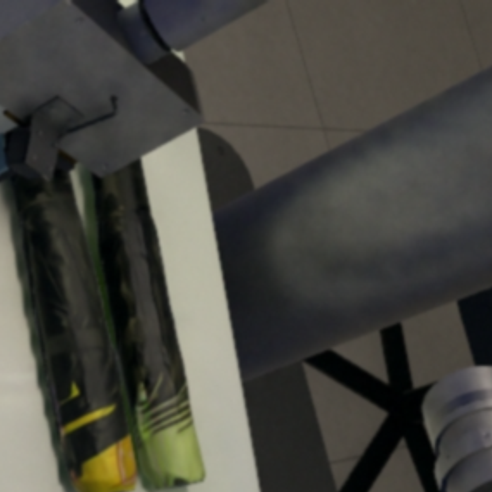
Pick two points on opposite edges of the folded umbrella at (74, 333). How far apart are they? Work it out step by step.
Actual size ≈ 4.8 cm
Edges: (38, 340), (106, 327)
Apparent size = √((106 − 38)² + (340 − 327)²) = 69 px
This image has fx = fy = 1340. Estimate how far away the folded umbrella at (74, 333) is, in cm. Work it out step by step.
Distance = focal length × actual size ÷ apparent size = 1340 × 4.8 ÷ 69 = 93.2 cm
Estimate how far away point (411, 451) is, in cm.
218.8
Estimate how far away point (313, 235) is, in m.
1.07
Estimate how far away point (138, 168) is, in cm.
99.1
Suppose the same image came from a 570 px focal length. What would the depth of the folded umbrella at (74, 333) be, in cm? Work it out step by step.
Distance = focal length × actual size ÷ apparent size = 570 × 4.8 ÷ 69 = 39.7 cm
